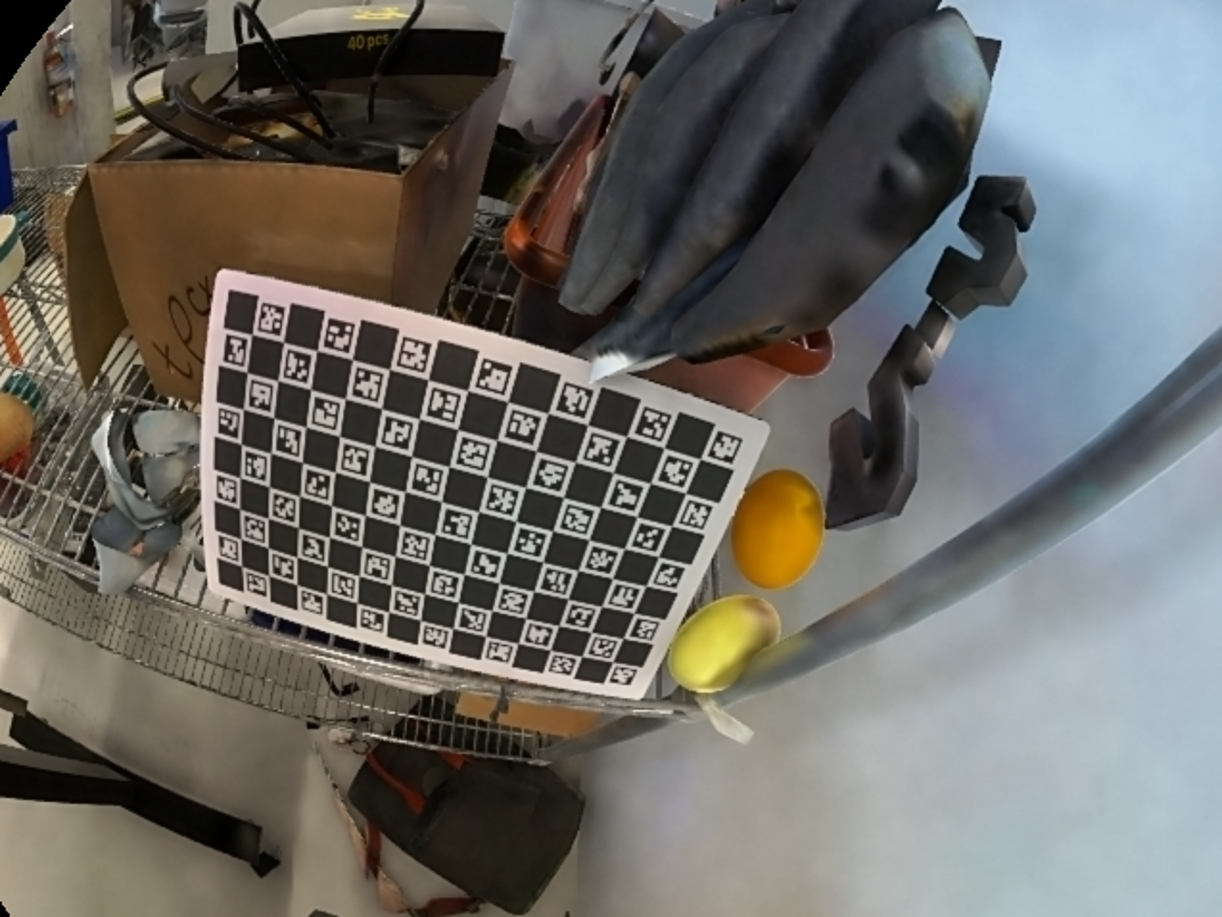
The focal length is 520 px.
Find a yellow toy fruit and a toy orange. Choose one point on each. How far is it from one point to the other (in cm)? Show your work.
Yellow toy fruit: at (731, 641), depth: about 29.4 cm
Toy orange: at (789, 541), depth: about 30.3 cm
Gap across the image: about 6.7 cm
Depth gap = 30.3 - 29.4 = 0.9 cm
Total distance = sqrt(gap across the image^2 + depth gap^2) = sqrt(6.7^2 + 0.9^2) = 6.8 cm
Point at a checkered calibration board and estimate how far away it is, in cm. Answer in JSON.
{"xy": [430, 447], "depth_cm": 24.1}
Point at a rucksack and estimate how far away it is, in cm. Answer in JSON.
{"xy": [463, 822], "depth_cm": 60.4}
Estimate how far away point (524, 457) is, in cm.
25.1
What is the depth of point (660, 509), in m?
0.28
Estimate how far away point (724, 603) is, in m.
0.31
